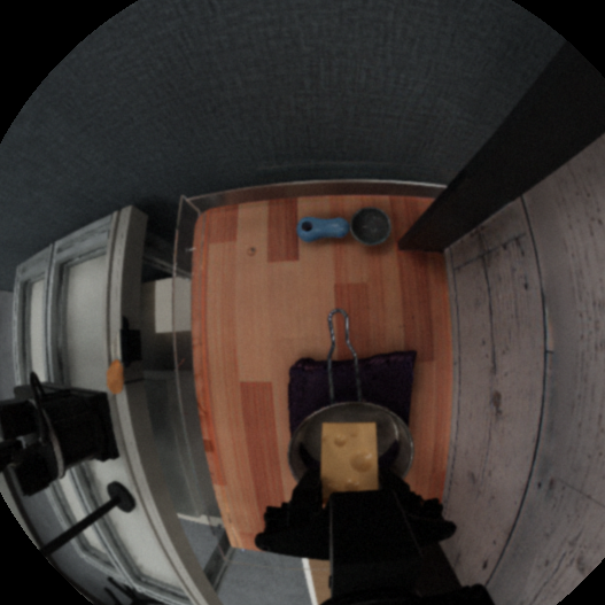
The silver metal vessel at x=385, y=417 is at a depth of 7 inches.
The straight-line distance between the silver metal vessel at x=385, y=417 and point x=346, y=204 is 8 inches.
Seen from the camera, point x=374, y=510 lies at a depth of 3 inches.
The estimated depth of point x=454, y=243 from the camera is 8 inches.
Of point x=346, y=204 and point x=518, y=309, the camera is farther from point x=346, y=204.
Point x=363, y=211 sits 9 inches from the camera.
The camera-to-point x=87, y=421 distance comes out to 8 inches.
